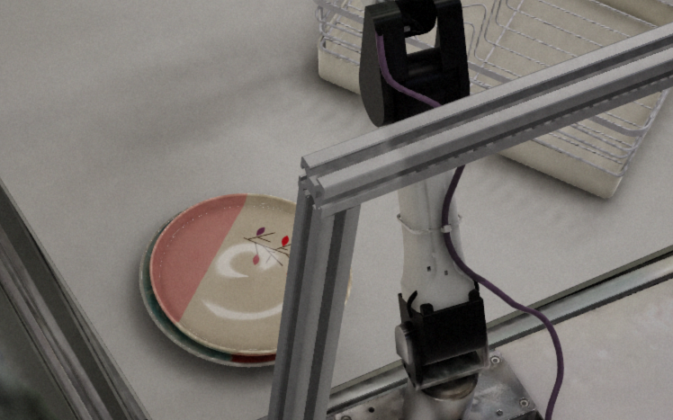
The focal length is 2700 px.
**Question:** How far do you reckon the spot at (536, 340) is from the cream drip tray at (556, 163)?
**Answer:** 0.8 feet

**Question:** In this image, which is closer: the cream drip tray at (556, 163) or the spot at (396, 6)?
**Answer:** the spot at (396, 6)

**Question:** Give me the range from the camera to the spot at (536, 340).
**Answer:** 9.4 feet

